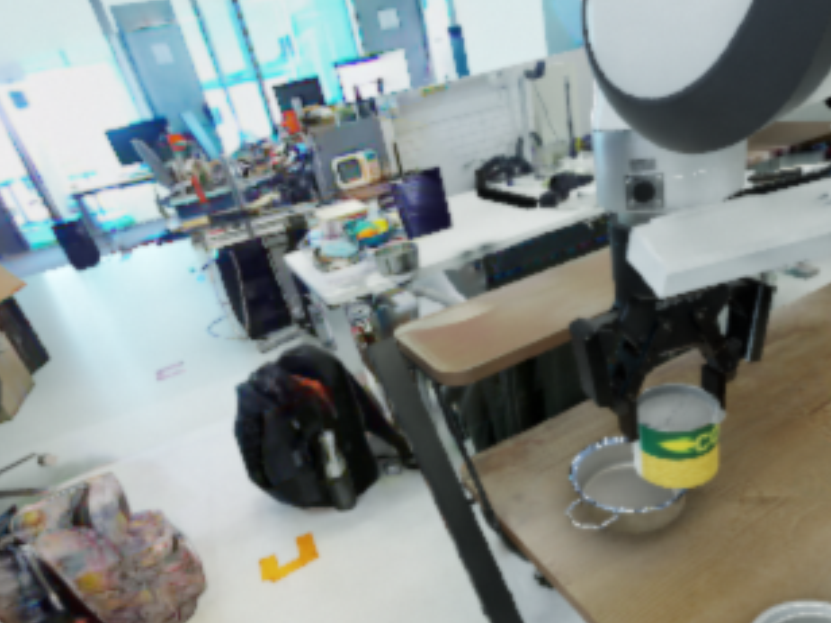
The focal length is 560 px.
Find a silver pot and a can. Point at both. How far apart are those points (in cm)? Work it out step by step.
Silver pot: at (608, 500), depth ≈ 49.2 cm
Can: at (683, 457), depth ≈ 41.3 cm
Difference across the image ≈ 6.1 cm
Depth difference = 49.2 − 41.3 = 7.9 cm
Straight-line distance = √(difference across the image² + depth difference²) = √(6.1² + 7.9²) = 10.0 cm
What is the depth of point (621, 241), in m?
0.355
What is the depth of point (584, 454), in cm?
50.8
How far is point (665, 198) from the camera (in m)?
0.318
